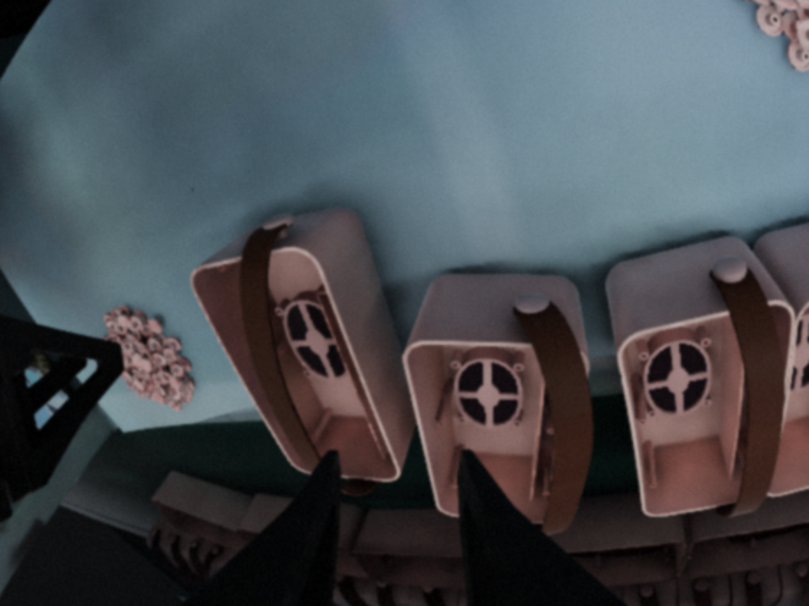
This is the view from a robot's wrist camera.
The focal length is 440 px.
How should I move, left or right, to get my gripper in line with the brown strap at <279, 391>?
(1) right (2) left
2
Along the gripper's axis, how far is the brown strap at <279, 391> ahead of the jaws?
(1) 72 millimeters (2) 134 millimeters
1
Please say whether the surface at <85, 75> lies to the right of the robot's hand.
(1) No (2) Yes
1
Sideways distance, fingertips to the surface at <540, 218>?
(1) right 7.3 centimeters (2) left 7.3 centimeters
1
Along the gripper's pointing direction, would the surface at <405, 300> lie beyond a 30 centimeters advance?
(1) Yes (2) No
2
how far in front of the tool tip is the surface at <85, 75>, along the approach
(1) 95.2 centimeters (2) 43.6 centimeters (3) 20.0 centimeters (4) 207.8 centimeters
3
